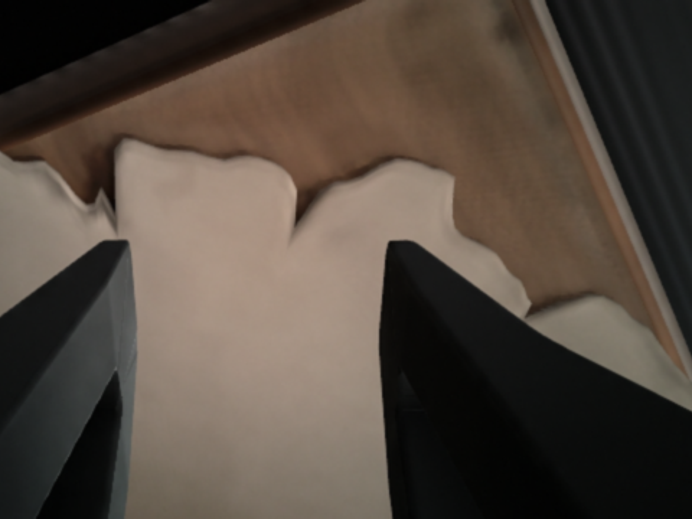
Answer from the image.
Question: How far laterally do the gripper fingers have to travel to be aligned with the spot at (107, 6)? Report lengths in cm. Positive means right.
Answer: -2.6

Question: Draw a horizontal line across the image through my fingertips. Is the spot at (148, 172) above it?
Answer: yes

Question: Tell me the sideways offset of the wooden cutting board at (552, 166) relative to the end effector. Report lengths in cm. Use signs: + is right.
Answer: +4.8

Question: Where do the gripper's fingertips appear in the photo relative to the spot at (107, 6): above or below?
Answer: below

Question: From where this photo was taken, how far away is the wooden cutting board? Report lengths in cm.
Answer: 17.7

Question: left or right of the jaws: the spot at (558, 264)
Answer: right

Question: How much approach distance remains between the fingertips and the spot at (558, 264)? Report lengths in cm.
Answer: 6.2

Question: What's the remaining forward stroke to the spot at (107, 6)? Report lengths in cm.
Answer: 8.8

